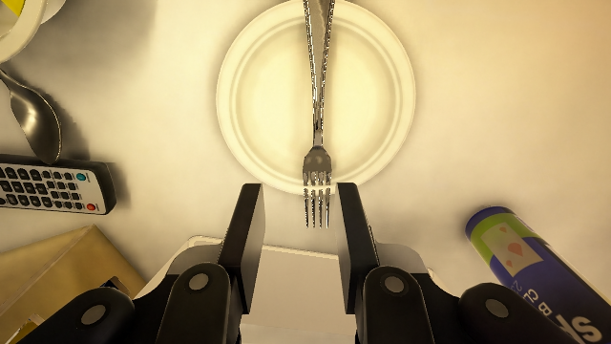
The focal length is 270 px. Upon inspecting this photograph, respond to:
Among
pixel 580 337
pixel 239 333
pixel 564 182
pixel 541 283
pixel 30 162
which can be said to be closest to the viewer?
pixel 239 333

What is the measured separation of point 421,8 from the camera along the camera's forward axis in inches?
7.60

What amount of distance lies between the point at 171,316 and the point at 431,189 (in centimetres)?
25.9

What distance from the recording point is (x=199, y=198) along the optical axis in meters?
0.269

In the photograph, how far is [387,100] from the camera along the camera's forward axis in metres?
0.217

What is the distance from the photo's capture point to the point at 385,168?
254 mm

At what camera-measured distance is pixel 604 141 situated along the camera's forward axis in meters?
0.241

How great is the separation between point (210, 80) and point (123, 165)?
0.390 ft

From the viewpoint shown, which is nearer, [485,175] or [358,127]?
[358,127]

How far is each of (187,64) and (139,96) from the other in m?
0.050

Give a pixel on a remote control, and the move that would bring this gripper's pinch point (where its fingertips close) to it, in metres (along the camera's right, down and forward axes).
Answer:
(37,187), offset (-0.228, 0.001, 0.132)

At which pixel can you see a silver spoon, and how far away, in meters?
[35,120], 0.227 meters

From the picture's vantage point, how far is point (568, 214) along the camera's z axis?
279mm

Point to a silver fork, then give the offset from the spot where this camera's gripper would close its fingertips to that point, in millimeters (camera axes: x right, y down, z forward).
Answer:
[323, 11], offset (13, -116, 74)

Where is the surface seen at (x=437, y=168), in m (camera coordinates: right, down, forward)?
(0.122, -0.003, 0.254)

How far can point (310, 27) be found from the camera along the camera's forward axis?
182mm

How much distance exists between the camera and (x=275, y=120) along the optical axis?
229mm

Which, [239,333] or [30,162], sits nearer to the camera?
[239,333]

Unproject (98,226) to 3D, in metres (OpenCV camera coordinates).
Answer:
(-0.215, 0.057, 0.285)

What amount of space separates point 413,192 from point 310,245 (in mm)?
120
